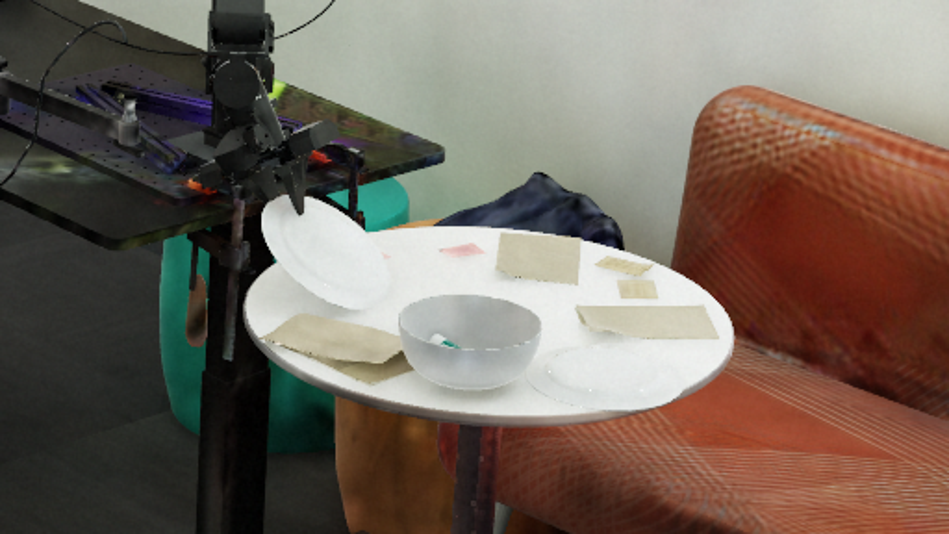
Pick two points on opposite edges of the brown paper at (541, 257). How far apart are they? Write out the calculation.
Real span ~ 10.8 cm
Edge pixels: (497, 252), (579, 262)
Span in the image = sqrt((579 - 497)**2 + (262 - 252)**2) = 83 px
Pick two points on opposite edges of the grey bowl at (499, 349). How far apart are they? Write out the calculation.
Real span ~ 16.2 cm
Edge pixels: (400, 342), (539, 342)
Span in the image = 539 - 400 = 139 px
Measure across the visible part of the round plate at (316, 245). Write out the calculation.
Real span ~ 18.6 cm
Edge pixels: (273, 200), (378, 305)
Span in the image = sqrt((378 - 273)**2 + (305 - 200)**2) = 148 px
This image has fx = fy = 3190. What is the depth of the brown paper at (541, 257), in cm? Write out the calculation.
Distance = focal length * real span / span in the image = 3190 * 10.8 / 83 = 415.1 cm
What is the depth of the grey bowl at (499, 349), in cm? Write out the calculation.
Distance = focal length * real span / span in the image = 3190 * 16.2 / 139 = 371.8 cm
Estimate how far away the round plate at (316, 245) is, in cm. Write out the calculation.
Distance = focal length * real span / span in the image = 3190 * 18.6 / 148 = 400.9 cm
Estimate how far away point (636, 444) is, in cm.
427.9
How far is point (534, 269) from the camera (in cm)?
408.4
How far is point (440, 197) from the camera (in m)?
5.388
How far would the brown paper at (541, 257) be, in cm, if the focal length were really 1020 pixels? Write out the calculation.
Distance = focal length * real span / span in the image = 1020 * 10.8 / 83 = 132.7 cm
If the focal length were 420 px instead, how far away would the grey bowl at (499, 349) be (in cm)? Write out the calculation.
Distance = focal length * real span / span in the image = 420 * 16.2 / 139 = 48.9 cm
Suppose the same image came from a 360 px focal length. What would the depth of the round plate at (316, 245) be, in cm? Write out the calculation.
Distance = focal length * real span / span in the image = 360 * 18.6 / 148 = 45.2 cm
